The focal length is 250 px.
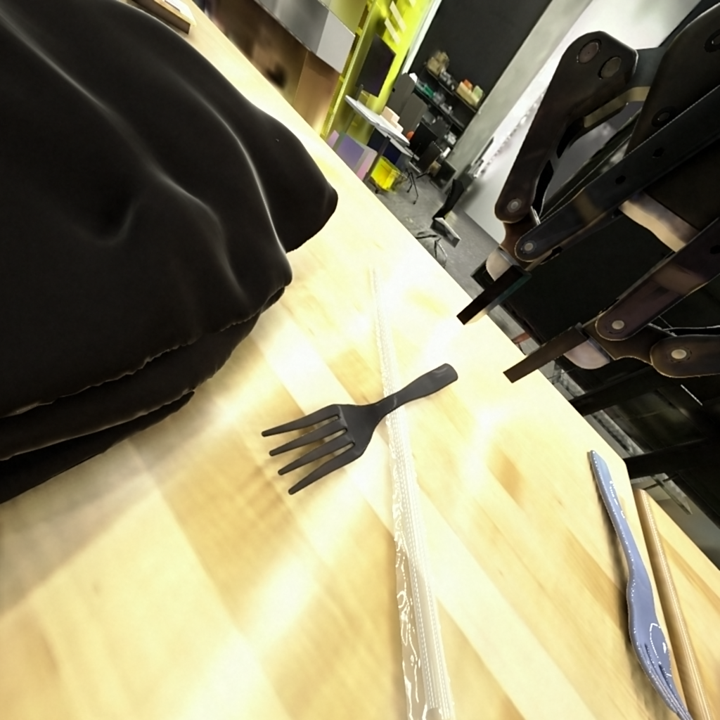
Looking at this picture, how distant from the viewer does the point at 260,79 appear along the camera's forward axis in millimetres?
384

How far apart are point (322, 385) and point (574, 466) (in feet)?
0.766

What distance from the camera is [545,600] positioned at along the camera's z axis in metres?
0.123

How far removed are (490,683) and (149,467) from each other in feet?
0.457

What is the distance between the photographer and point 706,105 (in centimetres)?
7.2

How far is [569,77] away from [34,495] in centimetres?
20.9

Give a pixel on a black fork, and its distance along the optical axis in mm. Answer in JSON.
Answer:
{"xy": [362, 430], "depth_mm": 118}

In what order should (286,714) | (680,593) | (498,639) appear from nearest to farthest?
(286,714) < (498,639) < (680,593)

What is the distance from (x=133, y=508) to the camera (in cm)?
6.9

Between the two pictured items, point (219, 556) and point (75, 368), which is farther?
point (219, 556)

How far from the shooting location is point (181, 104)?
0.072 m

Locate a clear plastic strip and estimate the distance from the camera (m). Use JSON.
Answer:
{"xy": [420, 684], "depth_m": 0.076}

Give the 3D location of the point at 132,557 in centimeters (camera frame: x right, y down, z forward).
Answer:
(-5.8, 5.0, 6.4)

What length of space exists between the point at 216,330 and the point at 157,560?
62mm

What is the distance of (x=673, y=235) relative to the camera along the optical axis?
0.085 metres

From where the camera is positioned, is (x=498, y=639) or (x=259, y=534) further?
(x=498, y=639)

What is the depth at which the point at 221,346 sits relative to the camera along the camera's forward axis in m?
0.077

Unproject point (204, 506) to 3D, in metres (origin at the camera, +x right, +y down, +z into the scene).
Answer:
(-0.047, 0.045, 0.077)

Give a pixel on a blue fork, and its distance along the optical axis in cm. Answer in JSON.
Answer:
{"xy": [643, 631], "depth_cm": 14.0}

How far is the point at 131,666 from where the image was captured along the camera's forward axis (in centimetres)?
5.6
